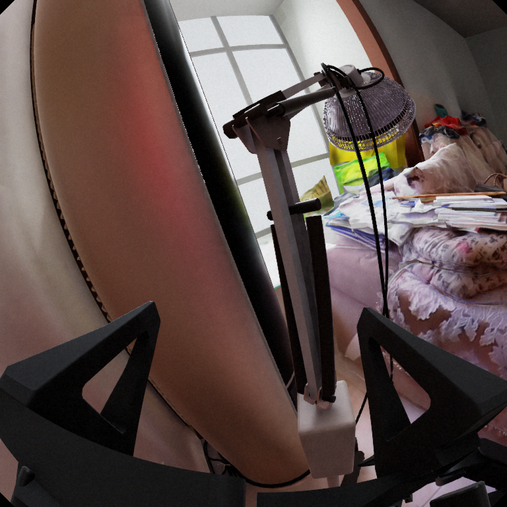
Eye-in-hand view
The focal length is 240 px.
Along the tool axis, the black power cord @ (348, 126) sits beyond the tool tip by 0.227 m.
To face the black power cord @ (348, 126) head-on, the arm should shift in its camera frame up.
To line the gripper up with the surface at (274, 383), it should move 0.035 m to the right and 0.384 m down.
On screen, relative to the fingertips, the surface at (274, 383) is lower.
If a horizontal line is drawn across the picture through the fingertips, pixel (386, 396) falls below it.
